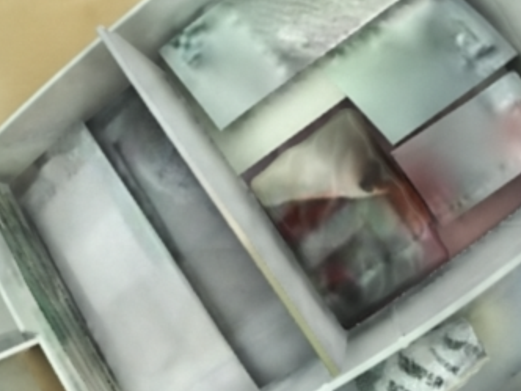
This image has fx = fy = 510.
the small square packet at (319, 211) width (real): 3.7 cm
